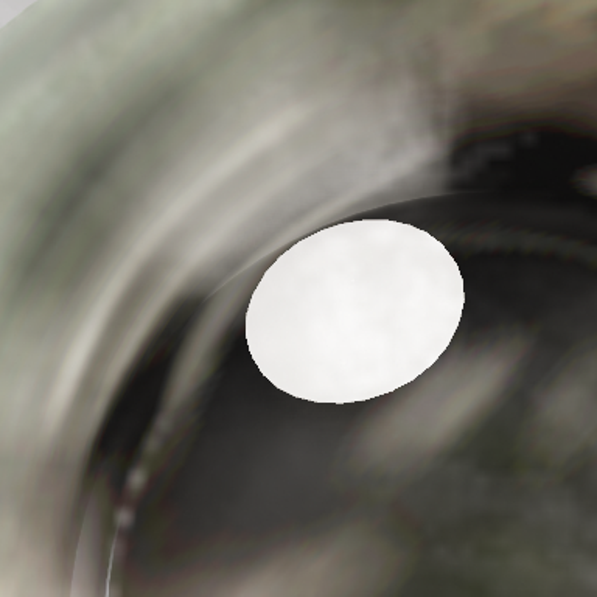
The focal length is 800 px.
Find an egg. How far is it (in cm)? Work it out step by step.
Position in the image: (364, 300)
Endpoints: (248, 346), (460, 276)
Size in the image = √((460 − 248)² + (346 − 276)²) = 223 px
Actual size ≈ 5.1 cm
Depth = focal length × actual size / size in the image = 800 × 5.1 / 223 = 18.3 cm
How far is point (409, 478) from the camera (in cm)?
20.1
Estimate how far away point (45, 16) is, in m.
0.108
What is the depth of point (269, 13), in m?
0.116
